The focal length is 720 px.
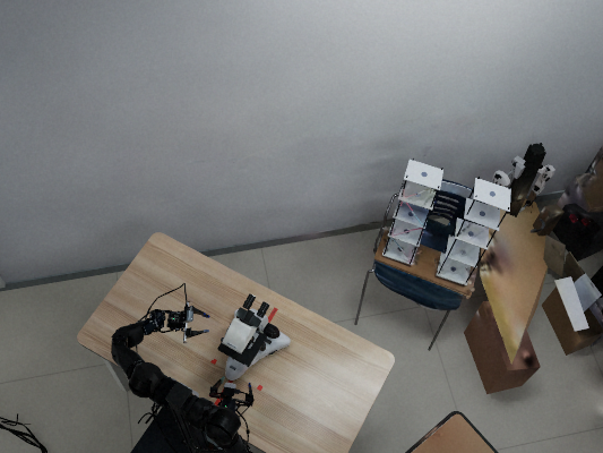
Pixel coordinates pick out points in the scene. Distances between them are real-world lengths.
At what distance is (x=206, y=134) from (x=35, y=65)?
0.770 m

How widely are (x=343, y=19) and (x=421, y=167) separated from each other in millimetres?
733

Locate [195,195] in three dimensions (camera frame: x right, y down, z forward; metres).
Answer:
(-0.508, -0.149, 3.445)

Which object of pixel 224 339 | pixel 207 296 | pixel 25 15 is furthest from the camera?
pixel 207 296

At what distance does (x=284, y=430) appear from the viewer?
9.248 ft

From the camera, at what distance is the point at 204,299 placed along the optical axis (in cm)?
308.3

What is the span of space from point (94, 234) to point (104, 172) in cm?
53.2

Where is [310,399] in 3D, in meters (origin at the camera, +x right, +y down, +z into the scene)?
(0.036, 0.690, 2.885)

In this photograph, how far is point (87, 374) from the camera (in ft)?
11.934

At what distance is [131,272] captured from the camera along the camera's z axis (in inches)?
123.39

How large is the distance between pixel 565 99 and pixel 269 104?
1431 millimetres

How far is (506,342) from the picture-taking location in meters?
3.303

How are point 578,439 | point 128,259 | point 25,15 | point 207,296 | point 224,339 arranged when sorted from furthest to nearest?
point 128,259
point 578,439
point 207,296
point 224,339
point 25,15

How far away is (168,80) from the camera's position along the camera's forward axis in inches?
107.41

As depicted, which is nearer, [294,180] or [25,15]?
[25,15]

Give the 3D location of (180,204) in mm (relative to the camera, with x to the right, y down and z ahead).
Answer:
(-586, -107, 3487)

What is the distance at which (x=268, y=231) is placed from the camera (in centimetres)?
390.0

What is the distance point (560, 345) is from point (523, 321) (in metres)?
0.453

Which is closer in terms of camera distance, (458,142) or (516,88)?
(516,88)

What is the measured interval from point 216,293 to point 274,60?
1.018 metres

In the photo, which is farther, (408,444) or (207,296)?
(408,444)

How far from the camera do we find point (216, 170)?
10.836ft

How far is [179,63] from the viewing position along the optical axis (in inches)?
104.83
